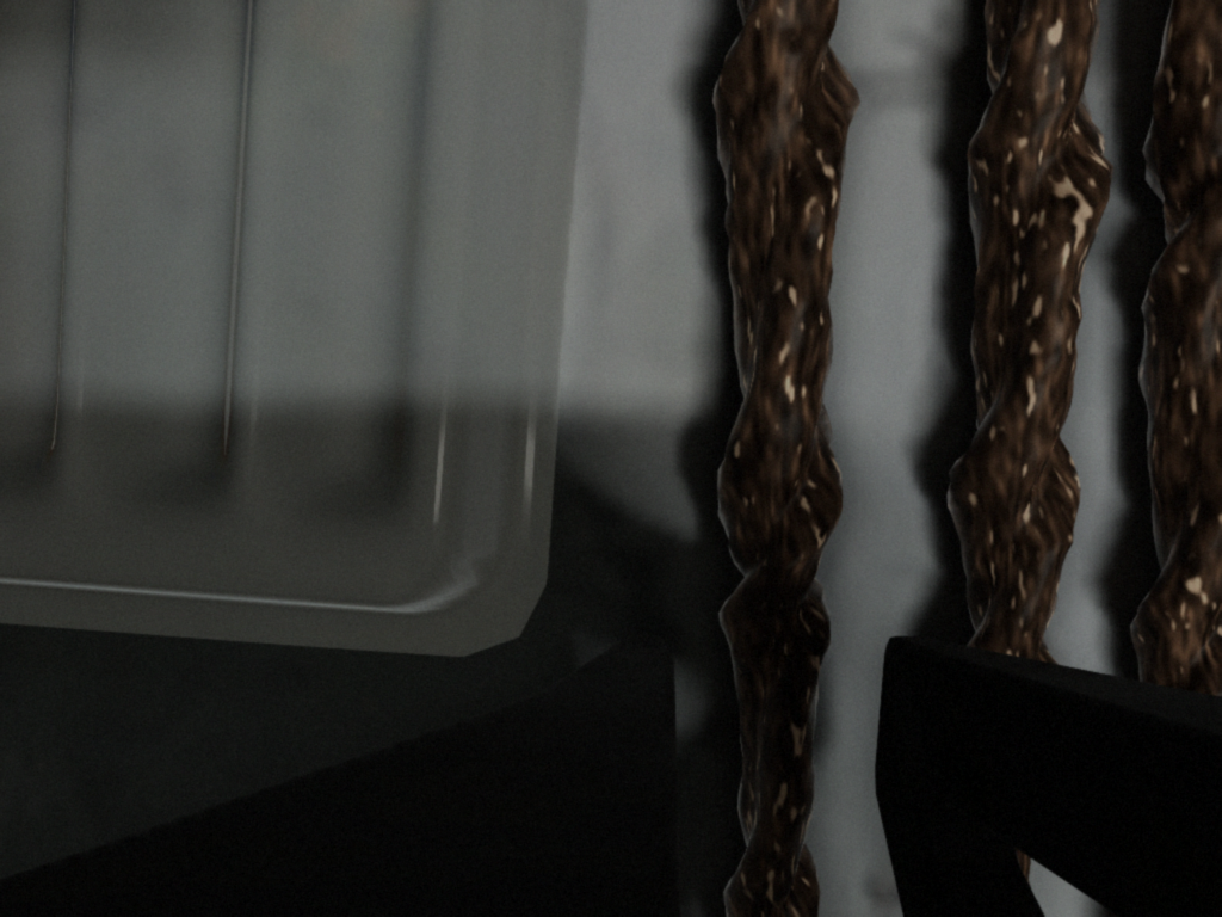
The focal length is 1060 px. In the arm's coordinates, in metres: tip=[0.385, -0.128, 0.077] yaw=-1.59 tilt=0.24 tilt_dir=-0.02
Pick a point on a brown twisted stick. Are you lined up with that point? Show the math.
Brown twisted stick: pixel (1032, 124)
Where the gripper would land: (760, 693)
Error right in the picture: about 0.022 m
Error up in the picture: about 0.048 m
Picture right, in the arm's axes = (cos(yaw), sin(yaw)) = (cos(-1.59), sin(-1.59)) = (-0.019, -1.000)
Picture up, in the arm's axes = (-sin(yaw), cos(yaw)) = (1.000, -0.019)
Move = error right * picture right + error up * picture up = 0.022 * (-0.019, -1.000) + 0.048 * (1.000, -0.019) = (0.048, -0.023) m
Goal = tip + move = (0.385, -0.128) + (0.048, -0.023) = (0.433, -0.151) m
Distance to move = sqrt(0.048^2 + (-0.023)^2) = 0.053 m
Lined up (within 0.02 m)? 0.053 >= 0.02, so no
